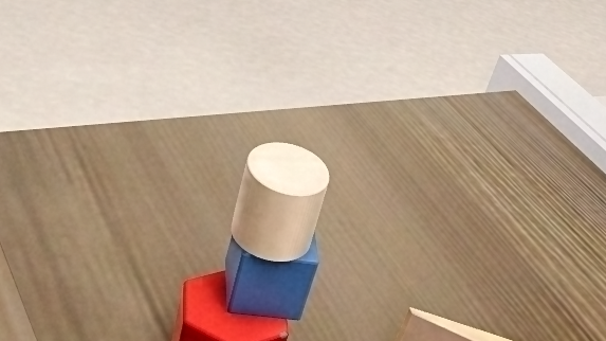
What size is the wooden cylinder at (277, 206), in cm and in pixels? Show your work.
Physical size ≈ 4.1 cm
Edges: (262, 258), (295, 145)
Apparent size = √((295 - 262)² + (258 - 145)²) = 118 px
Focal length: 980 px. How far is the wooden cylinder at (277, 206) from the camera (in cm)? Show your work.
Depth = focal length × physical size / apparent size = 980 × 4.1 / 118 = 34.1 cm
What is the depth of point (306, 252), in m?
0.346
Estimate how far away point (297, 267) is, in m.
0.345
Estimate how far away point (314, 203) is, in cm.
32.7
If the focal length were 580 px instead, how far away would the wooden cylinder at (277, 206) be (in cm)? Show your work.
Depth = focal length × physical size / apparent size = 580 × 4.1 / 118 = 20.2 cm
